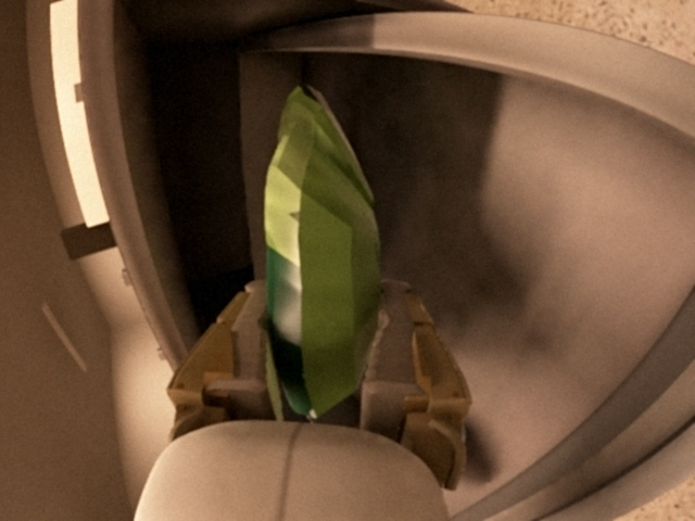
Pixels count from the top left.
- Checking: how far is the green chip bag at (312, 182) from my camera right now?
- Close to 13.1 centimetres.
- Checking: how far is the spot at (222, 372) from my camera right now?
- Close to 8.9 centimetres.
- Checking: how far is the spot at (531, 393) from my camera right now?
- Close to 20.1 centimetres.
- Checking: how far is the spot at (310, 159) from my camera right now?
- Close to 14.3 centimetres.
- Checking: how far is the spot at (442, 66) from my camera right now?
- Close to 19.8 centimetres.
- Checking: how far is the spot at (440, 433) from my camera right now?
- Close to 7.9 centimetres.
